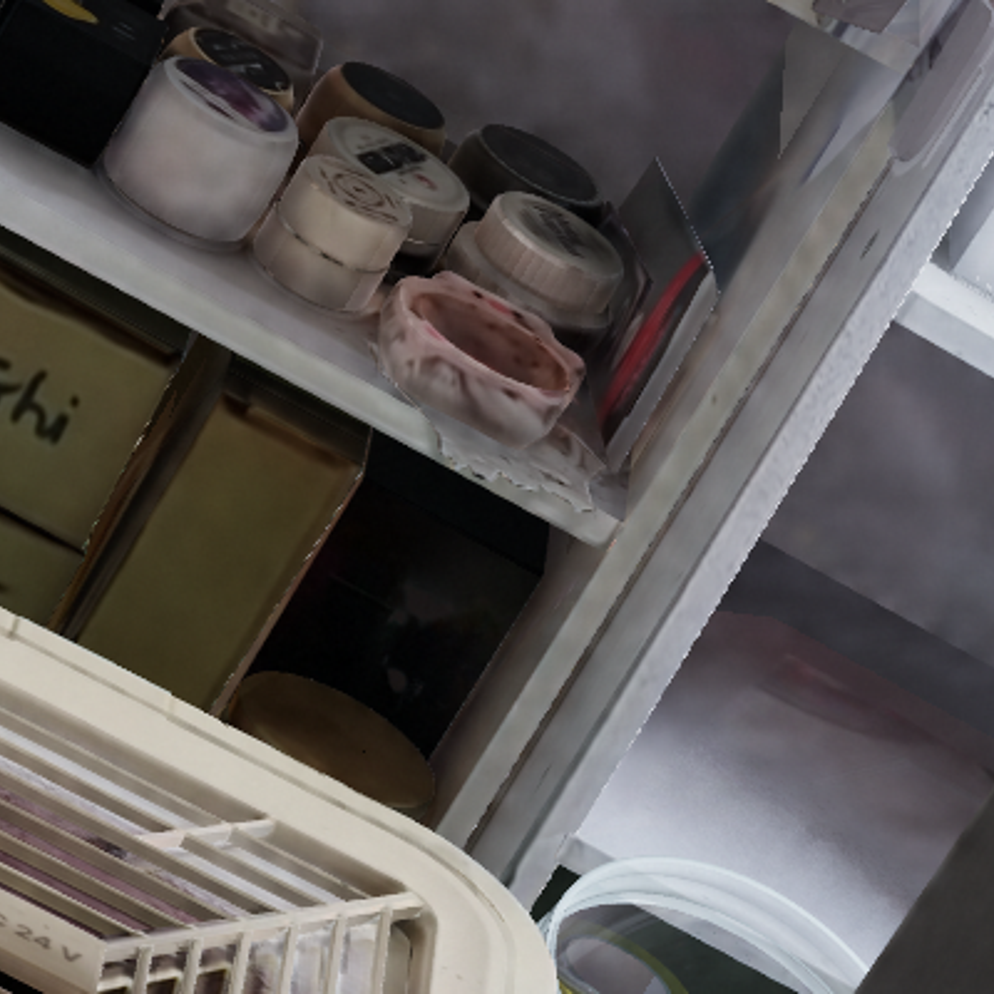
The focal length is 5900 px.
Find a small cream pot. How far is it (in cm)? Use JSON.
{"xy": [336, 244], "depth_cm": 124.8}
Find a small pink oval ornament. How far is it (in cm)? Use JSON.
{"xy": [433, 341], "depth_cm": 123.4}
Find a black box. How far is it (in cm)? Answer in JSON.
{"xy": [60, 65], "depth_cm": 124.3}
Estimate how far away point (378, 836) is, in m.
1.163
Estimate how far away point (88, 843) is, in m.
1.100
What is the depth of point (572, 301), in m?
1.288
